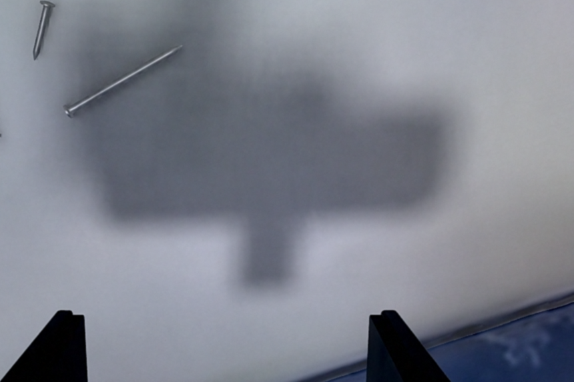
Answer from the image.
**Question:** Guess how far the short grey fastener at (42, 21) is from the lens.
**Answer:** 0.245 metres.

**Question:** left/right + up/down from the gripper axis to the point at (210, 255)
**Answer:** Left by 0.009 metres, then down by 0.023 metres.

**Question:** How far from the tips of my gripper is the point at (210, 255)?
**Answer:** 0.141 metres.

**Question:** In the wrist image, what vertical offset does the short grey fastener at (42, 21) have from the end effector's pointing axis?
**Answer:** Up by 0.088 metres.

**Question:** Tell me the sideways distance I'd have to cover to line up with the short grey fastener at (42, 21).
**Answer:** Left by 0.077 metres.

